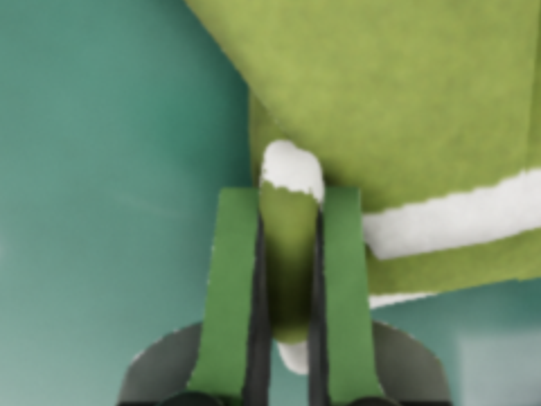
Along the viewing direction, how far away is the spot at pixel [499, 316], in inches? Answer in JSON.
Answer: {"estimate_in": 5.0}
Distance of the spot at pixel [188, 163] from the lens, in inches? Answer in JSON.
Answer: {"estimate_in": 4.2}
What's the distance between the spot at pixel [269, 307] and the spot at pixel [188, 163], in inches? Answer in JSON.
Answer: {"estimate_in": 1.4}
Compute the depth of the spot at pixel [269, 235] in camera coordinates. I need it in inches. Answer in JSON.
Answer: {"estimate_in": 3.4}
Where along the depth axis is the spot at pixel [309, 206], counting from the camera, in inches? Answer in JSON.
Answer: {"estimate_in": 3.4}
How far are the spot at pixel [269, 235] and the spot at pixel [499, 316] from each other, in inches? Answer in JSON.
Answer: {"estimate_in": 3.1}
